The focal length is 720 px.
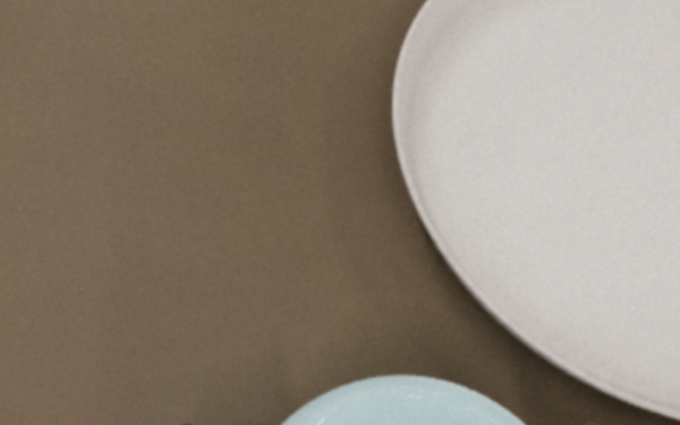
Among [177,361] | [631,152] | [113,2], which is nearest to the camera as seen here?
[177,361]

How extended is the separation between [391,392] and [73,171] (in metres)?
0.147

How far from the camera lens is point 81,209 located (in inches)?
8.54

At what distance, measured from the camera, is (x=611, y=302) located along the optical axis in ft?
0.683

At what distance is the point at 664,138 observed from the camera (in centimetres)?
23.7

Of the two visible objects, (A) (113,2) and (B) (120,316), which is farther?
(A) (113,2)

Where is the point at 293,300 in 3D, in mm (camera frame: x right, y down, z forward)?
(-13, 25, 207)

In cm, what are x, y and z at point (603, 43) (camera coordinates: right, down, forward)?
(9.3, -6.0, 25.5)

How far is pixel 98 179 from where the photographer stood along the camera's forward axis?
0.729ft

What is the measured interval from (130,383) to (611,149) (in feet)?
0.533

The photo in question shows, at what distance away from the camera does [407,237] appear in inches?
8.57

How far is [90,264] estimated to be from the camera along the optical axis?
20.9 centimetres

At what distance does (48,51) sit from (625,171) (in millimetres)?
195

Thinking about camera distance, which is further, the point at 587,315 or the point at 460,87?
the point at 460,87

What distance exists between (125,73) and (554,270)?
0.498 ft

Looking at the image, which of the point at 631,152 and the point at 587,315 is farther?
the point at 631,152

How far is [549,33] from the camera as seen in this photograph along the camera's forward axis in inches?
10.07

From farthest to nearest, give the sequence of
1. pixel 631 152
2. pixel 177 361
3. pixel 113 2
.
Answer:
pixel 113 2, pixel 631 152, pixel 177 361

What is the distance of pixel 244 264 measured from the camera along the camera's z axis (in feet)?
0.693

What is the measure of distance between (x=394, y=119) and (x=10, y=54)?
0.436 ft

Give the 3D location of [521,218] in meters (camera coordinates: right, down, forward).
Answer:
(0.055, 0.002, 0.220)

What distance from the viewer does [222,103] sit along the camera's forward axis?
0.238 metres
